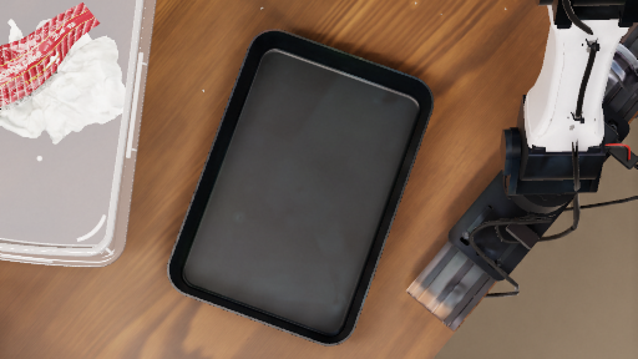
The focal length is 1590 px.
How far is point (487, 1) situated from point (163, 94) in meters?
0.333

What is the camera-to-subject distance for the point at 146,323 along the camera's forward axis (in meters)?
1.535

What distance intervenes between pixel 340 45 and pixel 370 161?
119 millimetres

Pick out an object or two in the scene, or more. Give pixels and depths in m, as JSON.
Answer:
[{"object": "red wrapper", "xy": [57, 38], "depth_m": 1.533}, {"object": "black tray", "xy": [342, 138], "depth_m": 1.555}, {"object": "white paper napkin", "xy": [85, 69], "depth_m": 1.535}]

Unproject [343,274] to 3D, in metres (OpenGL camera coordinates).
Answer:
(0.023, -0.092, -1.538)

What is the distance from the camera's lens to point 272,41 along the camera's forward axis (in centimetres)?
155.1

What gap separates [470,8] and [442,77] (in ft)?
0.248

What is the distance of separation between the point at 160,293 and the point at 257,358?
0.371 ft

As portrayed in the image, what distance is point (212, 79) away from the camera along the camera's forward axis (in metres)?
1.566

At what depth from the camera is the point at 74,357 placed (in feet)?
5.023

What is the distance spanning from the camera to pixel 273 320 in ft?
4.968

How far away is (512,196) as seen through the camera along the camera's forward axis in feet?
4.950

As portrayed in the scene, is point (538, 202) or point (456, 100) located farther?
point (456, 100)

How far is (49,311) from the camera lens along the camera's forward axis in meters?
1.537

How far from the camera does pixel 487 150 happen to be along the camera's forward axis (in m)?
1.557

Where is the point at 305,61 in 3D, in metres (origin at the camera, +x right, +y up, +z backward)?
(-0.013, 0.116, -1.565)
